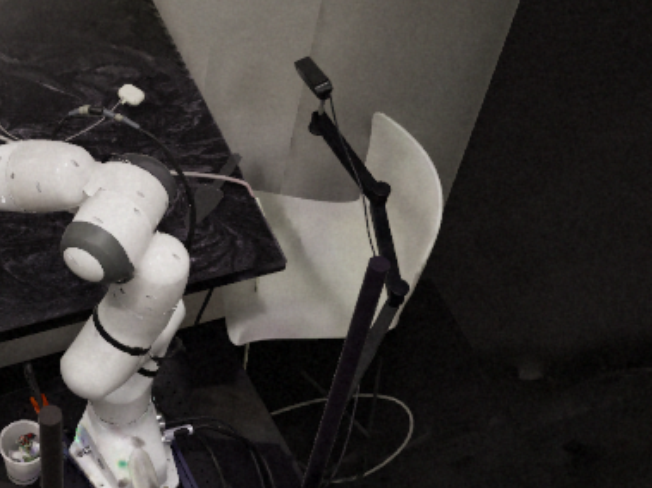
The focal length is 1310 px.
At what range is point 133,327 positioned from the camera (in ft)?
6.675

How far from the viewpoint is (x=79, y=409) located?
2509 mm

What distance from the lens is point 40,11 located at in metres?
3.061

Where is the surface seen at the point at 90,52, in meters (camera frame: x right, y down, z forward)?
(-0.547, -0.446, 3.003)

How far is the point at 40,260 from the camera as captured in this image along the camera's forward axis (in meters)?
2.620

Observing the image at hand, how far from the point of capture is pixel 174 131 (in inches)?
113.92

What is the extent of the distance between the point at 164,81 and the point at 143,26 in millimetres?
186

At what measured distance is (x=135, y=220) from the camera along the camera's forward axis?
73.96 inches

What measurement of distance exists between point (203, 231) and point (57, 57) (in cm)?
59.4

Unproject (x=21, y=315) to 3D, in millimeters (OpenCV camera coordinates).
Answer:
(-597, 140, 2532)

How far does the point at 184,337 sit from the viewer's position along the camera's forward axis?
266.9 centimetres

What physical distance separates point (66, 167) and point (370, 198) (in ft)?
2.553

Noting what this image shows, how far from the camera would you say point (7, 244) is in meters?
2.630

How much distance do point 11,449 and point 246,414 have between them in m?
0.467

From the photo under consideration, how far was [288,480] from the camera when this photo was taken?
2.511 m

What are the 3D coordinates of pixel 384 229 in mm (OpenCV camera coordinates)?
(109, -28, 2467)

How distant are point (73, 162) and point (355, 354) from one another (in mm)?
549
